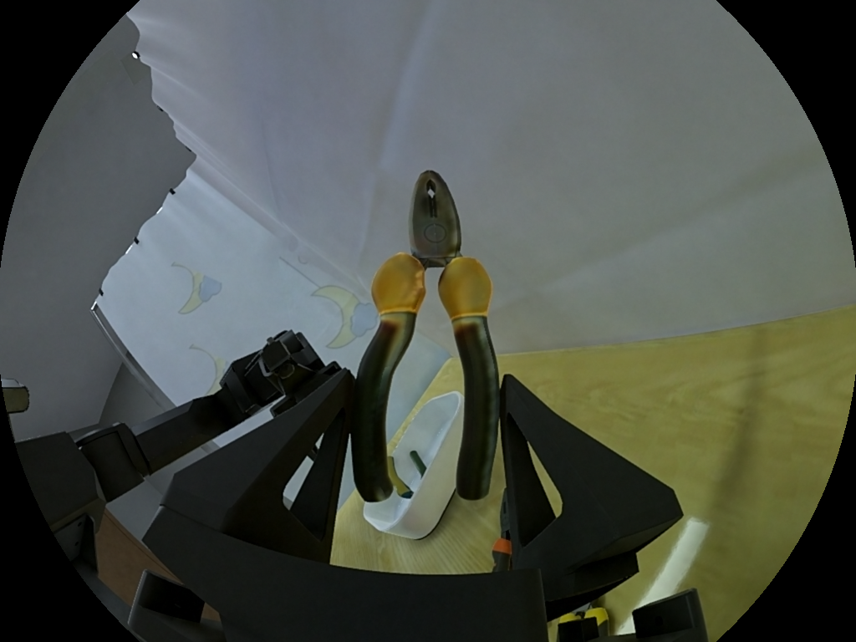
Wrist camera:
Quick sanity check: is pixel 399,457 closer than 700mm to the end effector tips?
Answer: Yes.
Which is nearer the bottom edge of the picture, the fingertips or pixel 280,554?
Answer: Pixel 280,554 is nearer the bottom of the picture than the fingertips.
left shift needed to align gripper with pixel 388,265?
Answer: Yes.
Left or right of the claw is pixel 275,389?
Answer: Left, no doubt.
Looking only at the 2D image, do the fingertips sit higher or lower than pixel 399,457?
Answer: The fingertips are higher in the 2D image.
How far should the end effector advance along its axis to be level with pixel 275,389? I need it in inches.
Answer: Estimated 8.8in.
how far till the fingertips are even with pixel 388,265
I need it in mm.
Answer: About 29mm along the axis.
